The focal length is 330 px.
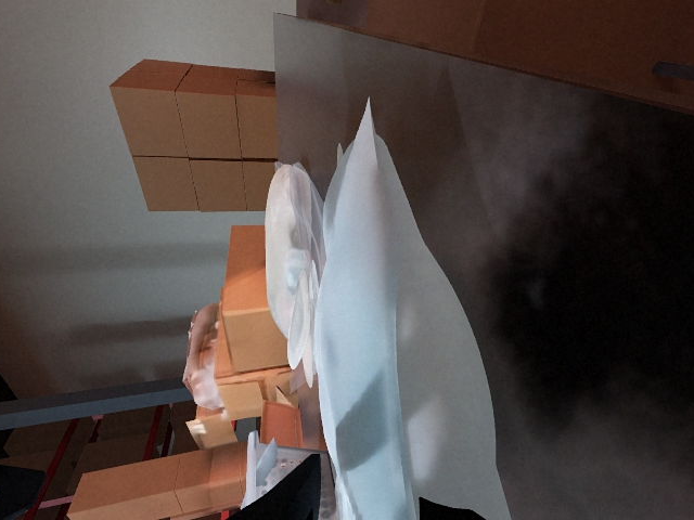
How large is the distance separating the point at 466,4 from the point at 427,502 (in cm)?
51.8

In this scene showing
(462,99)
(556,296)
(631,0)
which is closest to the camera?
(556,296)

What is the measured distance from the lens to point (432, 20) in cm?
49.4

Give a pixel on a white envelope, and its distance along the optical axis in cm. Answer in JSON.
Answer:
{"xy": [378, 488], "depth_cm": 7.5}

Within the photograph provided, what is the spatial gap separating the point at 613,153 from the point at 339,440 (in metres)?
0.099

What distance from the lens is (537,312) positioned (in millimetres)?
88

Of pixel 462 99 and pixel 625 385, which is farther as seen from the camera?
pixel 462 99

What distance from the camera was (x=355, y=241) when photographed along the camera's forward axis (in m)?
0.104

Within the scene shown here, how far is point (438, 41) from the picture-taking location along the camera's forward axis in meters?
0.478

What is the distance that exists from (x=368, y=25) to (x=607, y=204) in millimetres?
912

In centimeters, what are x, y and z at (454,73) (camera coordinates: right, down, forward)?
(4.0, -6.9, 12.1)

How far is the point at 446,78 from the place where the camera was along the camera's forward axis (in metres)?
0.127

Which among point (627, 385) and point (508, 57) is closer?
point (627, 385)

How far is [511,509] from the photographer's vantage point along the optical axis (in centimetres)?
10.3

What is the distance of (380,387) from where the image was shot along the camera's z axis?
8.3cm

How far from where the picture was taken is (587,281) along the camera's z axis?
7.3cm

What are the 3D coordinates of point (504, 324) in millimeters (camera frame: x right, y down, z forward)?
(50, 20, 102)

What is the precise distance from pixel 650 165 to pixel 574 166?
1.7 centimetres
